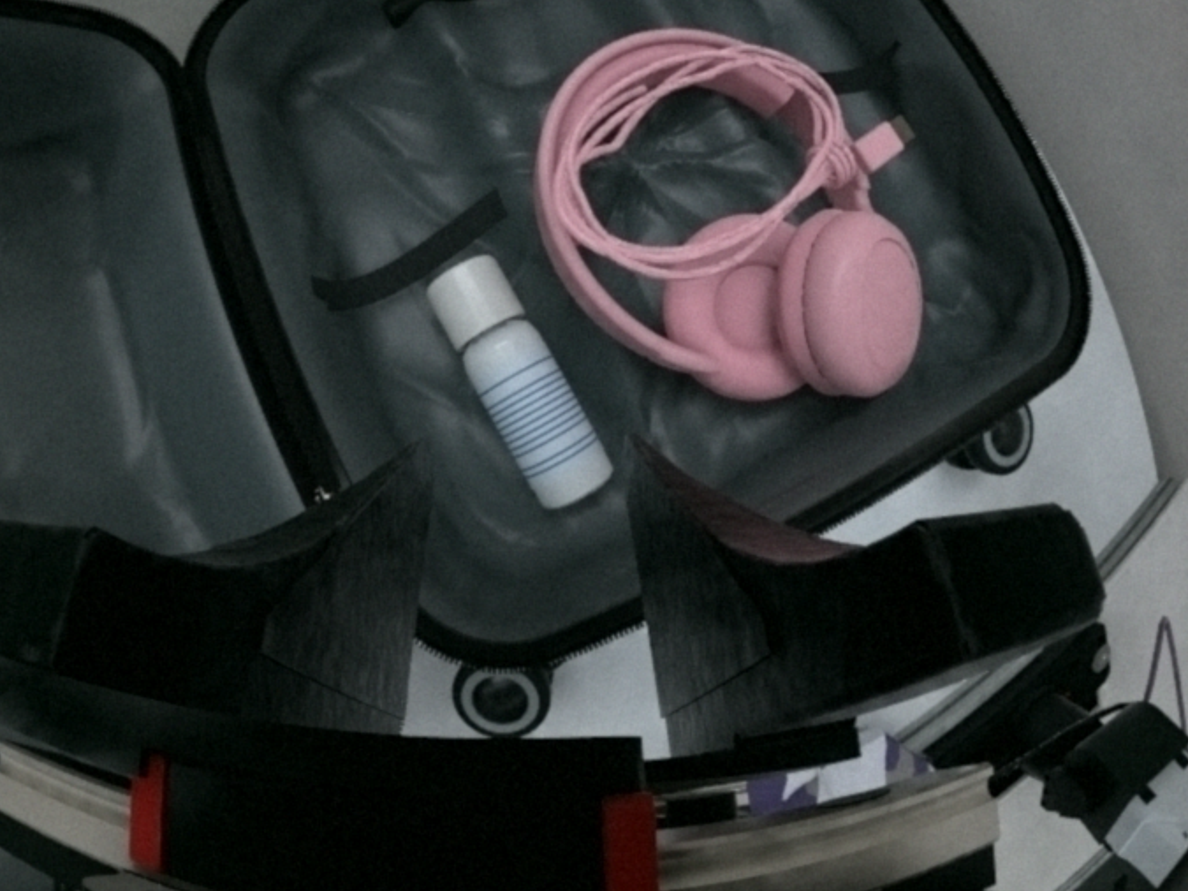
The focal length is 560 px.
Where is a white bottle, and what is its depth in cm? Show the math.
Location: (523, 367)
Endpoints: (500, 433), (571, 392)
Size in the image = √((571 - 500)² + (433 - 392)²) = 82 px
True size ≈ 4.0 cm
Depth = focal length × true size / size in the image = 560 × 4.0 / 82 = 27.3 cm
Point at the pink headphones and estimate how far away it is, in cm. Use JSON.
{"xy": [745, 291], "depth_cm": 25.5}
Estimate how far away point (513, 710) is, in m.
0.275
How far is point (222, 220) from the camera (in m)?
0.207
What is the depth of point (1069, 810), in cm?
19.8
